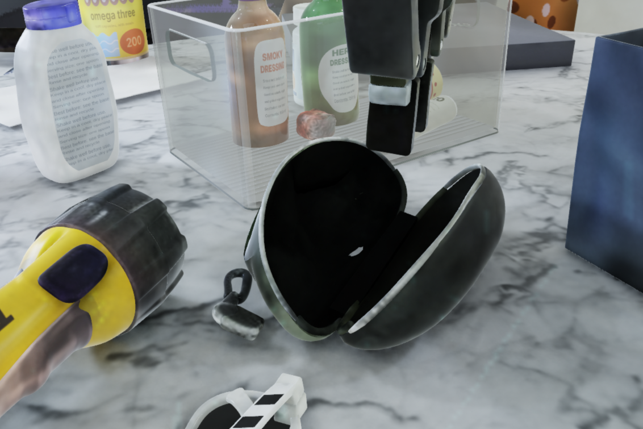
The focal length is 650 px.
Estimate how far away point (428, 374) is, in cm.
28.3
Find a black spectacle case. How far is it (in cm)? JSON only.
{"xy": [325, 190], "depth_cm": 40.7}
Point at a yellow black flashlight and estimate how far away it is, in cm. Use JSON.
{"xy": [62, 306], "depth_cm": 27.0}
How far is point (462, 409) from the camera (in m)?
0.26
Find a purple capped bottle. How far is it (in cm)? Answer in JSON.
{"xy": [75, 67], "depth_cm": 47.6}
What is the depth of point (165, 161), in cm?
53.3
